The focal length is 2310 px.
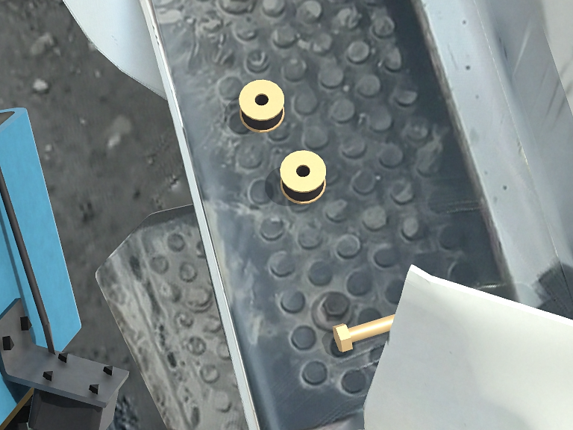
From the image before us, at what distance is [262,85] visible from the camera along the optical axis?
4.347 ft

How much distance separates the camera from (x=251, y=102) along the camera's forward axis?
1.32 meters

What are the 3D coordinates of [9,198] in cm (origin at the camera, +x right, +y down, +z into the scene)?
(-9.2, -0.5, 76.7)

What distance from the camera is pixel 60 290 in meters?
0.82

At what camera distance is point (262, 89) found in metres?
1.32

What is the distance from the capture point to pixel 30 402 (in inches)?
31.18

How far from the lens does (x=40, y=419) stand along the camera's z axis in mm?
761

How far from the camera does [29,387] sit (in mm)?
778

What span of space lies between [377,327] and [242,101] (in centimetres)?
15.6

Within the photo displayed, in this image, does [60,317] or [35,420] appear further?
[60,317]

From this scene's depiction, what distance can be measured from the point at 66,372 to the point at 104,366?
16 millimetres

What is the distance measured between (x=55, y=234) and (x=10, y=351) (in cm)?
7.0

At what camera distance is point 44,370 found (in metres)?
0.76

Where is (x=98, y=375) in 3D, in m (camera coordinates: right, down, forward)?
(-0.062, 0.053, 0.768)

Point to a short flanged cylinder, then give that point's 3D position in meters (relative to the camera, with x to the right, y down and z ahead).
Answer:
(254, 113), at (-0.018, -0.058, 1.317)

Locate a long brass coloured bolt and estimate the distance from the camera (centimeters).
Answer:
(365, 330), 126.5 centimeters

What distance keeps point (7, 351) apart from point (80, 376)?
26mm
